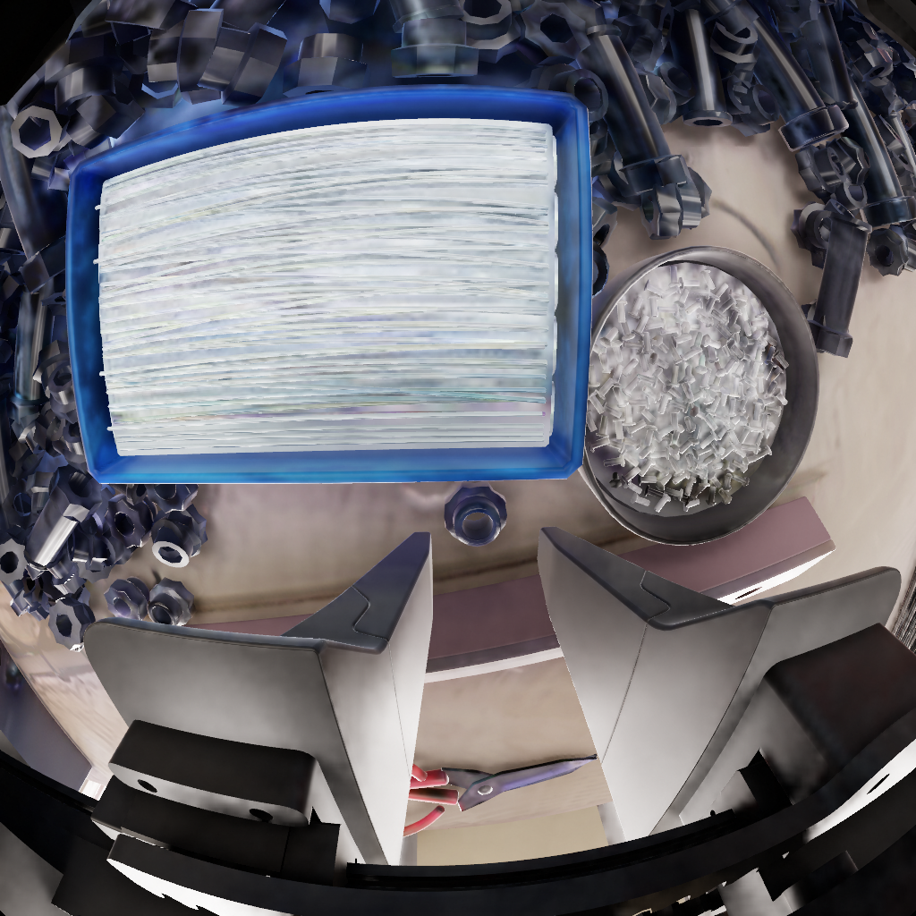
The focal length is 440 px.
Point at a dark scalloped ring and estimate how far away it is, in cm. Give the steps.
Position in the image: (478, 501)
Edge pixels: (444, 513), (507, 513)
Size in pixels = 507 - 444 = 63 px
Actual size: about 1.8 cm
Depth = focal length * actual size / size in pixels = 440 * 1.8 / 63 = 12.6 cm
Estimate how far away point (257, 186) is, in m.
0.067
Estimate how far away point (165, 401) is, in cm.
7.8
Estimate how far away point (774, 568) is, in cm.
12.2
